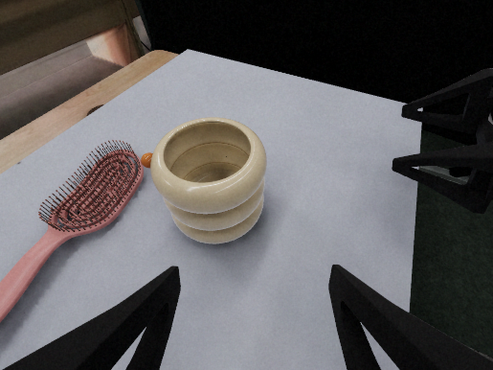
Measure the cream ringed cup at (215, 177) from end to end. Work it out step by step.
True span ~ 12.4 cm
Endpoints: (184, 122), (246, 232)
Span in the image = sqrt((246 - 184)**2 + (232 - 122)**2) = 126 px
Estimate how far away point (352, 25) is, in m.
1.032
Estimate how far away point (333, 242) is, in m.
0.254
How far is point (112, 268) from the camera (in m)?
0.234
